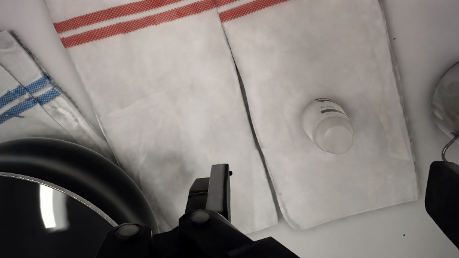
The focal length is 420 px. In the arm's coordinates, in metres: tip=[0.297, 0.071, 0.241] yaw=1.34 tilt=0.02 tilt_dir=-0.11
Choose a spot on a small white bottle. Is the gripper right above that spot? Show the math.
Small white bottle: pixel (324, 119)
Spot straight below the gripper: (269, 58)
Offset right in the picture ≈ 0.045 m
Offset up in the picture ≈ -0.045 m
Picture right, in the arm's axes = (cos(yaw), sin(yaw)) = (cos(1.34), sin(1.34)) = (0.229, 0.973)
Picture up, in the arm's axes = (-sin(yaw), cos(yaw)) = (-0.973, 0.229)
Move = offset right × picture right + offset up × picture up = 0.045 × (0.229, 0.973) + (-0.045) × (-0.973, 0.229) = (0.054, 0.033) m
New position = tip + move = (0.297, 0.071) + (0.054, 0.033) = (0.351, 0.104) m
Distance to move = √(0.054² + 0.033²) = 0.063 m
Lined up (within 0.02 m)? 0.063 ≥ 0.02, so no
